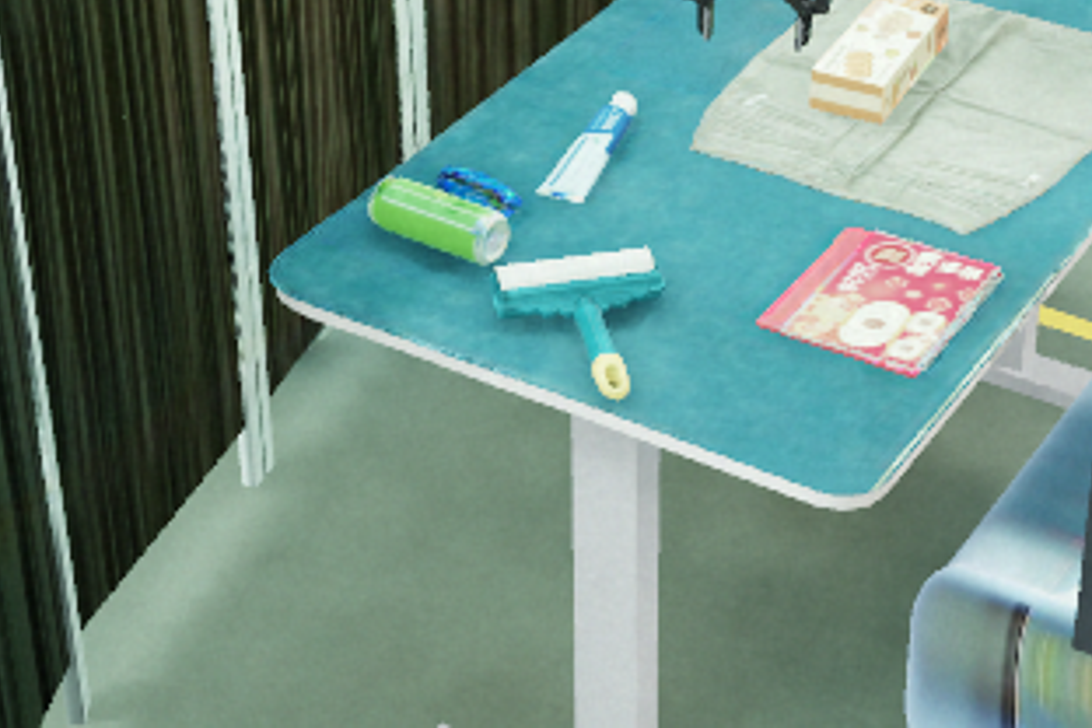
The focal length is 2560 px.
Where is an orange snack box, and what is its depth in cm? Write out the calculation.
Location: (859, 89)
Edges: (847, 30), (913, 83)
Span in the image = sqrt((913 - 847)^2 + (83 - 30)^2) = 85 px
True span ≈ 9.9 cm
Distance from the camera = focal length * true span / span in the image = 2560 * 9.9 / 85 = 298.2 cm
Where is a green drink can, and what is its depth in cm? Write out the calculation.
Location: (390, 194)
Edges: (371, 195), (507, 244)
Span in the image = sqrt((507 - 371)^2 + (244 - 195)^2) = 145 px
True span ≈ 15.5 cm
Distance from the camera = focal length * true span / span in the image = 2560 * 15.5 / 145 = 273.7 cm
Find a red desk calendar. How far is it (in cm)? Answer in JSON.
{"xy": [845, 302], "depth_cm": 258.6}
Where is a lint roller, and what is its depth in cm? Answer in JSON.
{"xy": [642, 281], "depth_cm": 258.1}
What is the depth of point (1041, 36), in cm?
309.3
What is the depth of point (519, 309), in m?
2.551
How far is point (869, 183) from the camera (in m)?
2.797
